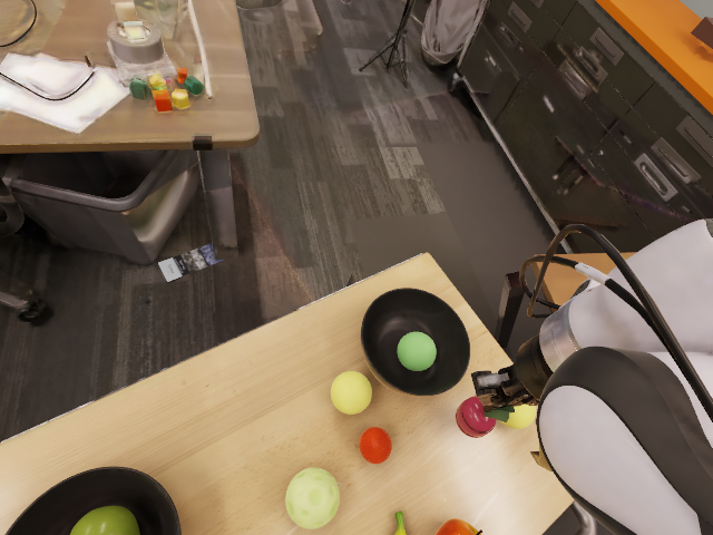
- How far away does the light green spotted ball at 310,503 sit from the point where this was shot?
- Around 452 mm
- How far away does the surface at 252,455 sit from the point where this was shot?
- Around 522 mm
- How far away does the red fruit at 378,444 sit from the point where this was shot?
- Around 512 mm
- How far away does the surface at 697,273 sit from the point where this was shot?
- Around 246 mm
